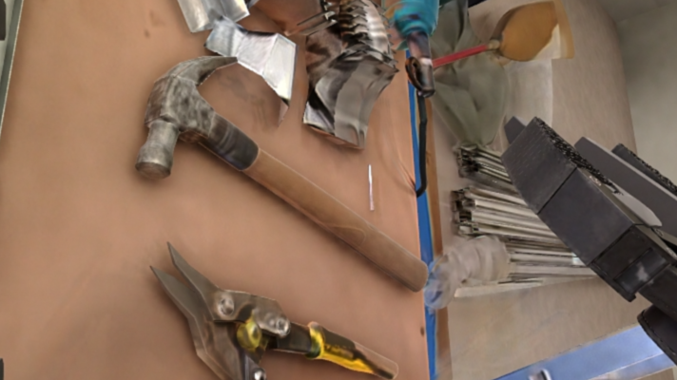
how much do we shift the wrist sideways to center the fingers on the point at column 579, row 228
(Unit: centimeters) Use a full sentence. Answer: Taken left-right from the claw, the point at column 579, row 228 is located 19.0 cm right.
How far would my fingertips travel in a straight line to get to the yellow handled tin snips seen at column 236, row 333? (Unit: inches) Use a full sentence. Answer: The gap between the jaw tips and the yellow handled tin snips seen at column 236, row 333 is about 9.6 in.
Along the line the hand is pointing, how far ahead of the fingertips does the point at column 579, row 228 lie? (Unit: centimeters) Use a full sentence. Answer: The remaining forward travel before the fingers are even with the point at column 579, row 228 is 8.7 cm.
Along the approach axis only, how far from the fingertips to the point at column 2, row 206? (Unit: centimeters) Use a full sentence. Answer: Projected onto the approach axis, the distance from the fingertips to the point at column 2, row 206 comes to 13.7 cm.
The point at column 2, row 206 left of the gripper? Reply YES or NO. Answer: YES
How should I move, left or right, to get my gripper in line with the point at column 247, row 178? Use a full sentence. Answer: Horizontally, the point at column 247, row 178 is offset from the gripper to the right.
